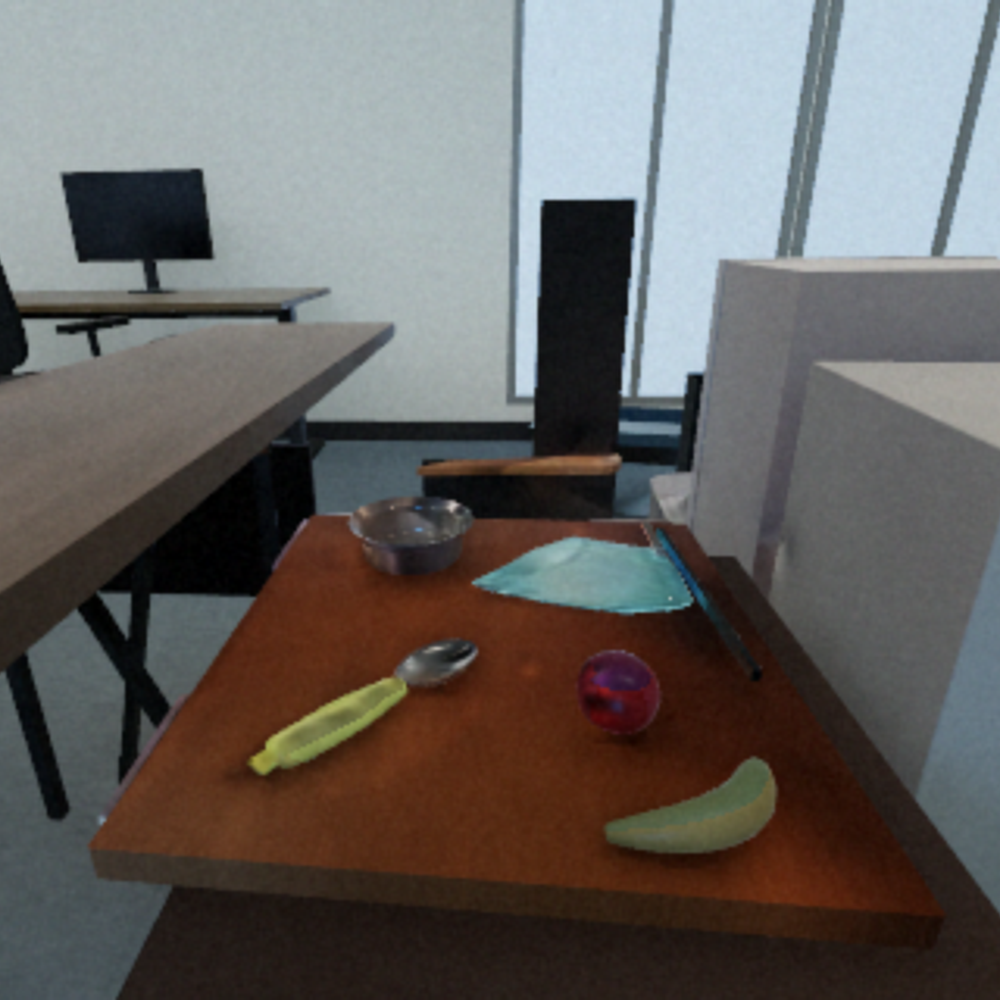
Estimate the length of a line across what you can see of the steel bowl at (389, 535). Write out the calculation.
Physical size ≈ 8.7 cm
Edges: (359, 535), (462, 535)
Size in pixels = 462 − 359 = 103 px
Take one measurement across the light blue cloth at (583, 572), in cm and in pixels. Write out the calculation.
Physical size ≈ 13.3 cm
Edges: (509, 563), (687, 587)
Size in pixels = √((687 − 509)² + (587 − 563)²) = 180 px
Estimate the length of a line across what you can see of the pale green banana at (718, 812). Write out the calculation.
Physical size ≈ 6.6 cm
Edges: (636, 849), (774, 788)
Size in pixels = √((774 − 636)² + (849 − 788)²) = 151 px
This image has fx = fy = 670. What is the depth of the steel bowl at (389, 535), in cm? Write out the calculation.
Depth = focal length × physical size ÷ size in pixels = 670 × 8.7 ÷ 103 = 56.6 cm
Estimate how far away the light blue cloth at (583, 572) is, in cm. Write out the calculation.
Depth = focal length × physical size ÷ size in pixels = 670 × 13.3 ÷ 180 = 49.5 cm
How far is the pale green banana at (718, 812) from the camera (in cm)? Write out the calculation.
Depth = focal length × physical size ÷ size in pixels = 670 × 6.6 ÷ 151 = 29.3 cm
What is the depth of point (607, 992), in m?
0.25
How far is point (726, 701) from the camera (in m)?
0.38
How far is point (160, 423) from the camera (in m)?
0.31
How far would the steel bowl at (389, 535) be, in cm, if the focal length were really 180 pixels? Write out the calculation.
Depth = focal length × physical size ÷ size in pixels = 180 × 8.7 ÷ 103 = 15.2 cm
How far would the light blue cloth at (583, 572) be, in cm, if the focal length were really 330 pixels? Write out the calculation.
Depth = focal length × physical size ÷ size in pixels = 330 × 13.3 ÷ 180 = 24.4 cm
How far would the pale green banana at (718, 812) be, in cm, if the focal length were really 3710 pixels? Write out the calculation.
Depth = focal length × physical size ÷ size in pixels = 3710 × 6.6 ÷ 151 = 162.2 cm
